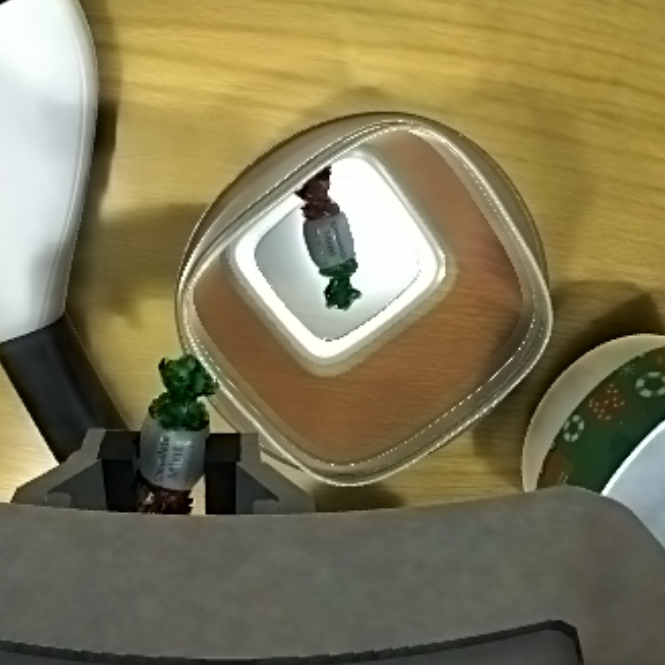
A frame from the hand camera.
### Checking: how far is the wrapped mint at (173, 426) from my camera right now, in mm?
153

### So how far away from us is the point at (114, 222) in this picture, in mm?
237

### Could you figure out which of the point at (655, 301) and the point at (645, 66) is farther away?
point at (655, 301)

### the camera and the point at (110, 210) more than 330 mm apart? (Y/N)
N

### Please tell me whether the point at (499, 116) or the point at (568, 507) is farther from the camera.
point at (499, 116)

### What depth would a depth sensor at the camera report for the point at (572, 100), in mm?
251

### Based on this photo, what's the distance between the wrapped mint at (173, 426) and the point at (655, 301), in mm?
266

